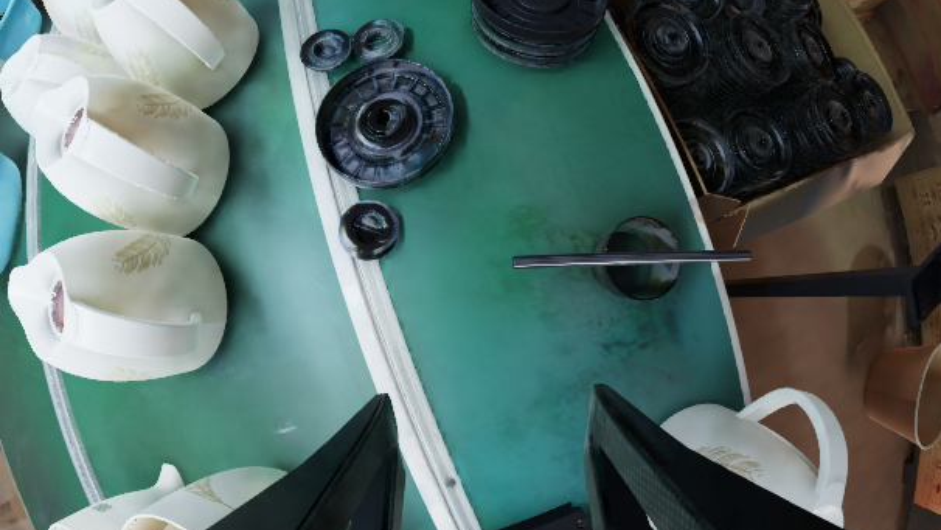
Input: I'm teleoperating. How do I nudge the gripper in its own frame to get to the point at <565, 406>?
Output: Right 8.0 centimetres, down 21.2 centimetres, forward 20.6 centimetres
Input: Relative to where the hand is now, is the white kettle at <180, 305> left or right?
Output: Left
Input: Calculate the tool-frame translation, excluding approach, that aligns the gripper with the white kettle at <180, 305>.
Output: Left 26.9 centimetres, down 7.7 centimetres
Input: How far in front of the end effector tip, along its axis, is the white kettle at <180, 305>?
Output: 18.9 centimetres
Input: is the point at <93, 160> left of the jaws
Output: Yes
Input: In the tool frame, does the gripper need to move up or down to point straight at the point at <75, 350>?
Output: Down
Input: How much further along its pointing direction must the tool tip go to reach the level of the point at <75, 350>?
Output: 8.6 centimetres
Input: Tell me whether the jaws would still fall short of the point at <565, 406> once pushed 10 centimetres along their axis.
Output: Yes
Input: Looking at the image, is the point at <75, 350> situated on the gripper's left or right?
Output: Left
